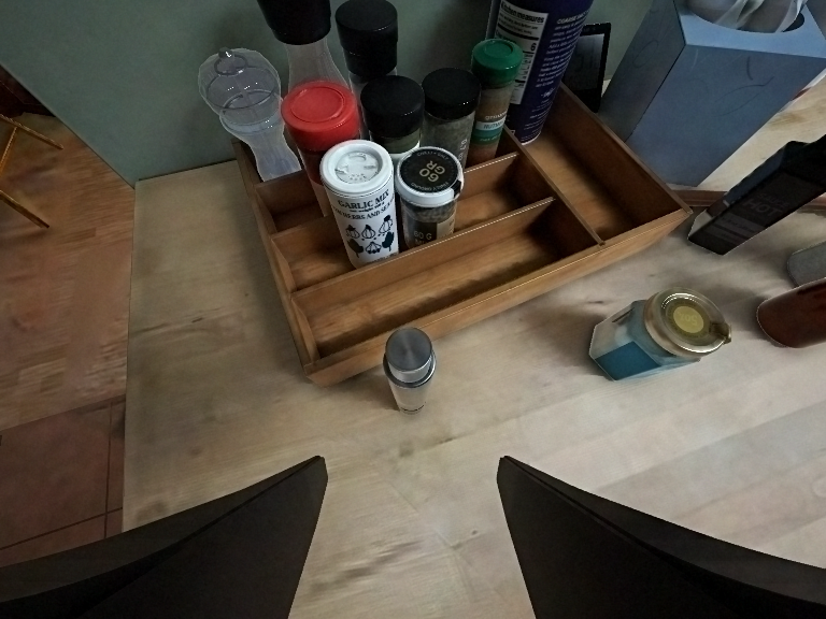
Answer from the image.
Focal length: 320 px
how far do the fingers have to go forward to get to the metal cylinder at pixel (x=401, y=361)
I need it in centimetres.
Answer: 3.6 centimetres
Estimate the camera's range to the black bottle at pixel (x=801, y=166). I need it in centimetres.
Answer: 24.3 centimetres
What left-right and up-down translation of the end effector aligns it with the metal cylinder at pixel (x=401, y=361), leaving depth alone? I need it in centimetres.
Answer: left 0.4 centimetres; up 1.5 centimetres
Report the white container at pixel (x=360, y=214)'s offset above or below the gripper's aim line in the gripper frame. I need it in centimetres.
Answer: up 4.8 centimetres
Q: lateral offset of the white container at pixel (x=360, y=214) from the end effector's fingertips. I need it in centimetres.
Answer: left 3.7 centimetres
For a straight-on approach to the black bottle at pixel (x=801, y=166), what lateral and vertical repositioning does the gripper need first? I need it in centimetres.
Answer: right 29.7 centimetres; up 7.8 centimetres
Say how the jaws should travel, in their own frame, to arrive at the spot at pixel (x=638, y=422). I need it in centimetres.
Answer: right 18.8 centimetres; down 11.3 centimetres; forward 12.2 centimetres
